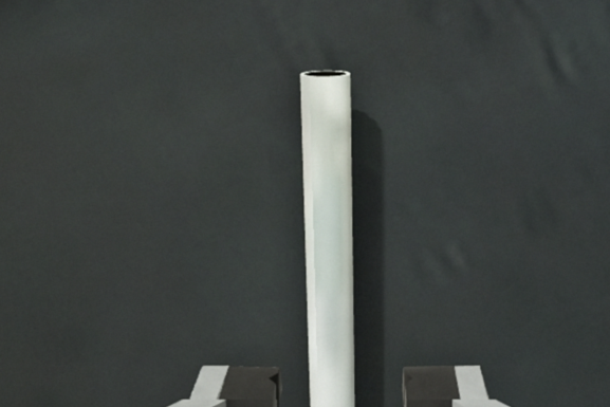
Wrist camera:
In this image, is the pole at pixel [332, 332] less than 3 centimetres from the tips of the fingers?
Yes.
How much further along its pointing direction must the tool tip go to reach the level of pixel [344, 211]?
Approximately 1.8 centimetres.
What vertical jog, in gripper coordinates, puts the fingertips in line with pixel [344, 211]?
Up 3.2 centimetres.
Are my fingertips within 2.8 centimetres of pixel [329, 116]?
No.
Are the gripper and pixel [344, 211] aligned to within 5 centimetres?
Yes.
